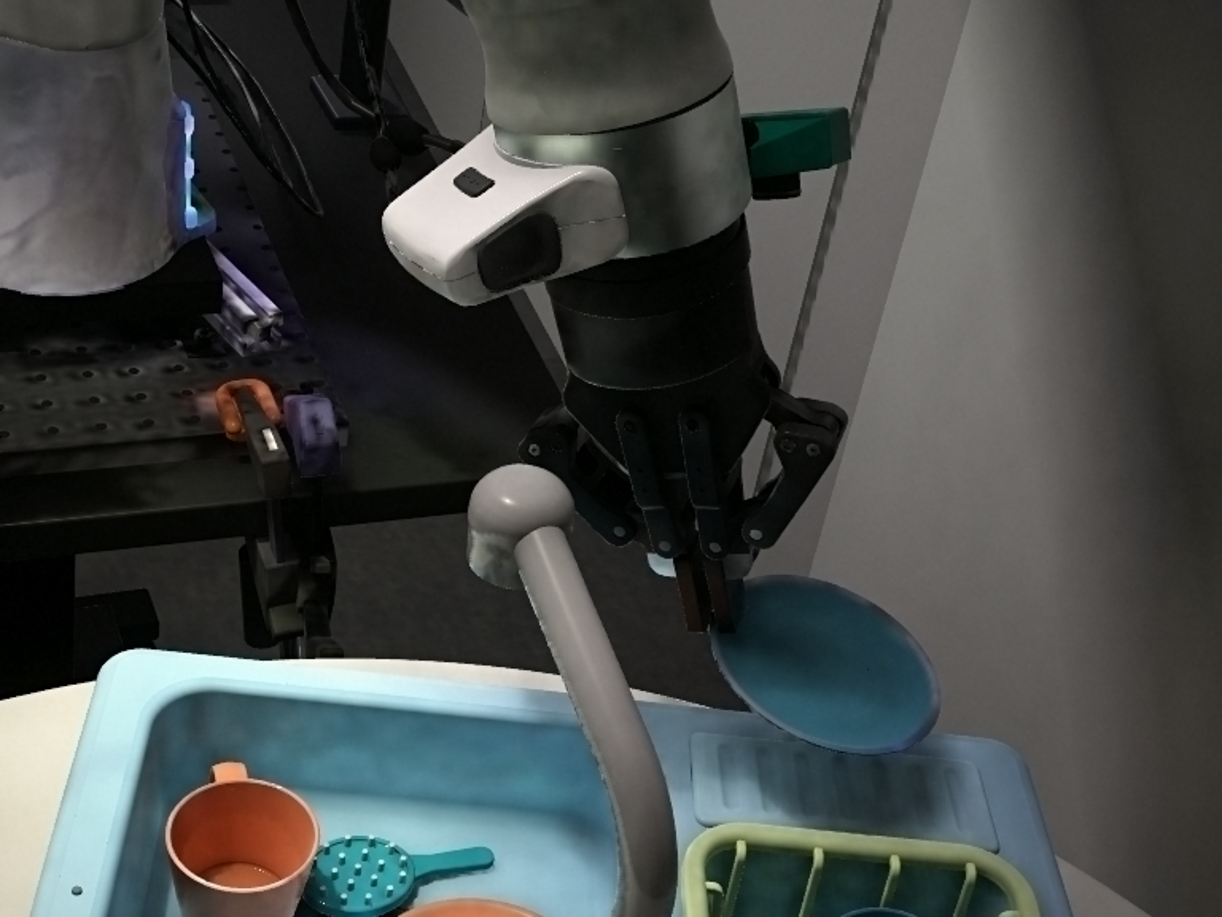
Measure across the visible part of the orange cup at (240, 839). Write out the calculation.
Physical size: about 5.8 cm
Endpoints: (165, 839), (319, 839)
Size in the image = 319 - 165 = 154 px
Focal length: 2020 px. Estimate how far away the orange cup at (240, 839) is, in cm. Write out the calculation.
Depth = focal length * physical size / size in the image = 2020 * 5.8 / 154 = 76.1 cm
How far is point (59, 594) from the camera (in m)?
1.394
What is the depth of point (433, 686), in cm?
84.1
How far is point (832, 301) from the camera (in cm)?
233.4
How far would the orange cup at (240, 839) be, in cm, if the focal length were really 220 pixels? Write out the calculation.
Depth = focal length * physical size / size in the image = 220 * 5.8 / 154 = 8.3 cm
